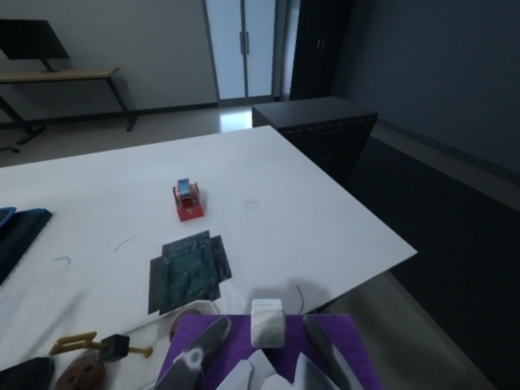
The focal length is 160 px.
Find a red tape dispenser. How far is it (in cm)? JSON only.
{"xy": [182, 190], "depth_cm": 40.7}
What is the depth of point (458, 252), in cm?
114.8
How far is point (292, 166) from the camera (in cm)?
59.9
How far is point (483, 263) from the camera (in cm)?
109.1
